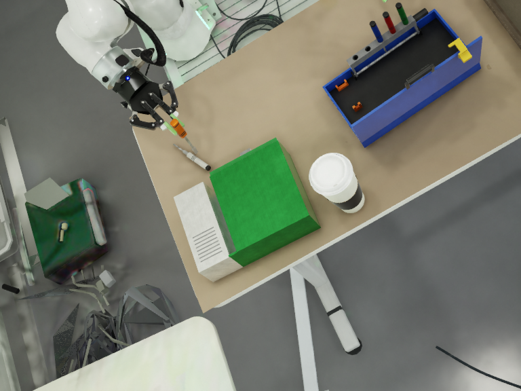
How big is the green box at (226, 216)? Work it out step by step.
Actual span ≈ 29.0 cm
Edge pixels: (186, 237), (301, 179)
Span in the image = sqrt((301 - 186)^2 + (237 - 179)^2) = 129 px
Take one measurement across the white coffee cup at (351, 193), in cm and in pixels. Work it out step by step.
Actual span ≈ 6.5 cm
Edge pixels: (336, 206), (360, 187)
Span in the image = sqrt((360 - 336)^2 + (206 - 187)^2) = 31 px
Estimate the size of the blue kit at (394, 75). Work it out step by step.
Actual span ≈ 31.7 cm
Edge pixels: (340, 113), (456, 34)
Span in the image = sqrt((456 - 340)^2 + (113 - 34)^2) = 140 px
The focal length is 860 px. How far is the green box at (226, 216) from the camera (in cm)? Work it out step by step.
Distance from the camera = focal length * actual span / span in the image = 860 * 29.0 / 129 = 193.3 cm
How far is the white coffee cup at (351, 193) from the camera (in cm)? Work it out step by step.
Distance from the camera = focal length * actual span / span in the image = 860 * 6.5 / 31 = 180.3 cm
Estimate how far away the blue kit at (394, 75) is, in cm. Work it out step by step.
Distance from the camera = focal length * actual span / span in the image = 860 * 31.7 / 140 = 194.7 cm
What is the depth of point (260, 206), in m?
1.907
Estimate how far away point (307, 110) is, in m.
2.052
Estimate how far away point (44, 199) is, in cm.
329.5
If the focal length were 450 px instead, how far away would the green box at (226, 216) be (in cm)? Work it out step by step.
Distance from the camera = focal length * actual span / span in the image = 450 * 29.0 / 129 = 101.2 cm
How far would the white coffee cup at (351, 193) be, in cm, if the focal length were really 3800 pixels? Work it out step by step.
Distance from the camera = focal length * actual span / span in the image = 3800 * 6.5 / 31 = 796.8 cm
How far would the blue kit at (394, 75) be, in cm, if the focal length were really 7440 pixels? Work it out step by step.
Distance from the camera = focal length * actual span / span in the image = 7440 * 31.7 / 140 = 1684.6 cm
